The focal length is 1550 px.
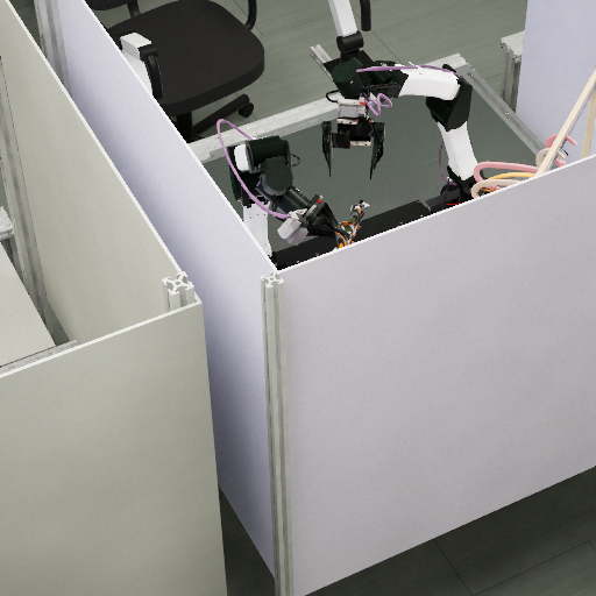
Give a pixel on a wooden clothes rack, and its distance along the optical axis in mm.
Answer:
[560, 141], 3231 mm

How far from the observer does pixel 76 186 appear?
10.010ft

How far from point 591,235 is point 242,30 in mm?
2317

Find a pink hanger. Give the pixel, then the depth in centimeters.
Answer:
(476, 178), 351.0 centimeters

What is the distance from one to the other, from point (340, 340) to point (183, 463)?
356 millimetres

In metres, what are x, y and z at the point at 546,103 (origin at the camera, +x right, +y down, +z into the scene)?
(0.650, -0.510, 4.043)

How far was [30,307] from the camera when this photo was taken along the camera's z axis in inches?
147.46

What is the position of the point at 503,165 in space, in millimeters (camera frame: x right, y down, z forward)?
(456, -293, 3435)

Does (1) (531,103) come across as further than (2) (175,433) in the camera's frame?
Yes

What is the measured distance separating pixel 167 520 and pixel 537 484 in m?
0.956

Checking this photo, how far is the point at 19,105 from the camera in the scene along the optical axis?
10.842ft

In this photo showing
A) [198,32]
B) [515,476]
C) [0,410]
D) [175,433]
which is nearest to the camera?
[0,410]

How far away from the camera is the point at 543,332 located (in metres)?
3.014

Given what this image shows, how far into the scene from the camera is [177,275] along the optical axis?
2.488m

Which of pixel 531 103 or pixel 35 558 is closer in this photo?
pixel 35 558

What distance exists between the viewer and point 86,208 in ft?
9.948

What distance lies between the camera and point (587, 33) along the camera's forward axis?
3.740m

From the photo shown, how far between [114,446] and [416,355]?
0.600m

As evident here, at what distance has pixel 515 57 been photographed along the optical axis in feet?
14.456
